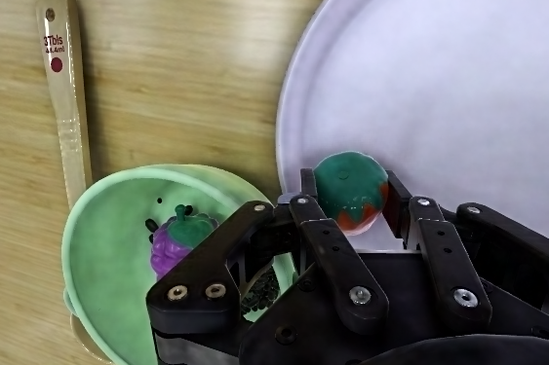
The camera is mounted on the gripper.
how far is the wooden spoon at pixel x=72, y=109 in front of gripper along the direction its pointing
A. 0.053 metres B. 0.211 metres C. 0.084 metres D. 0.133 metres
A.
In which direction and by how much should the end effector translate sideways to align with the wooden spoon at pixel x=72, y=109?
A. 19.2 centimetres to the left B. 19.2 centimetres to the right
A.
